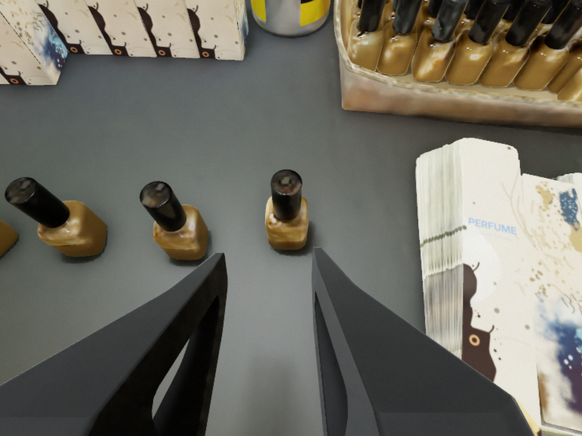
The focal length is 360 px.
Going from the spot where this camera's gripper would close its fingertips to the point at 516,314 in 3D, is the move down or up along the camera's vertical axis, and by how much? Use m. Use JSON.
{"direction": "down", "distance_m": 0.033}

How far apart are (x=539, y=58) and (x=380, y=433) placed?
308mm

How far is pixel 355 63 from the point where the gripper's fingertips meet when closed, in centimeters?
22.0

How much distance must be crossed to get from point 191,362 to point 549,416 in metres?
0.17

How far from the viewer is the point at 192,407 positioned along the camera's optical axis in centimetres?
9.4

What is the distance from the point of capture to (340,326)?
2.57 inches

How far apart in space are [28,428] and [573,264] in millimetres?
242

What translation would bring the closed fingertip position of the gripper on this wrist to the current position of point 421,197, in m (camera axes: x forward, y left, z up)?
(0.117, -0.094, 0.029)

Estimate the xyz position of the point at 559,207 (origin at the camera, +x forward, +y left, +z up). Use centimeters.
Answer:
(21.3, -16.0, 0.6)

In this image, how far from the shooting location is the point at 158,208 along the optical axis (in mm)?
172

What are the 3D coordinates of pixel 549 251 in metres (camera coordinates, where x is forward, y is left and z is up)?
(0.200, -0.144, -0.019)

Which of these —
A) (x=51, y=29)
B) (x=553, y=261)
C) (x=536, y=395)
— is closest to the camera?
(x=536, y=395)

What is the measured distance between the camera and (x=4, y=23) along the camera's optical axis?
243mm

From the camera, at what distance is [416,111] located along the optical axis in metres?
0.27

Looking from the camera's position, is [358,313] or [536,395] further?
[536,395]

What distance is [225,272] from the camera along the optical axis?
12.1 centimetres

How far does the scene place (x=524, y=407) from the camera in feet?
0.54

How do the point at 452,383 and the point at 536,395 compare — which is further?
the point at 536,395

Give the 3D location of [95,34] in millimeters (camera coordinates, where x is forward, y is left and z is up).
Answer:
(289, 158, 148)

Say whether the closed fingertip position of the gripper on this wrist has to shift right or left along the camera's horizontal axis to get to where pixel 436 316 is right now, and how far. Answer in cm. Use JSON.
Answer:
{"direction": "right", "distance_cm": 8.8}

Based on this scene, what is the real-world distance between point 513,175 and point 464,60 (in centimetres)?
10.1

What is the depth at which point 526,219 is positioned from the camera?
208mm

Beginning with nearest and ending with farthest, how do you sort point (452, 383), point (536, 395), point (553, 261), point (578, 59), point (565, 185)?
point (452, 383), point (536, 395), point (553, 261), point (565, 185), point (578, 59)

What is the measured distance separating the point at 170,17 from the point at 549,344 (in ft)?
1.05

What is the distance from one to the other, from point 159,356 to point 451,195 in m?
0.20

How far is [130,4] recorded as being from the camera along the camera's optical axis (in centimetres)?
26.3

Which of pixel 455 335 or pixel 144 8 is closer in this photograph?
pixel 455 335
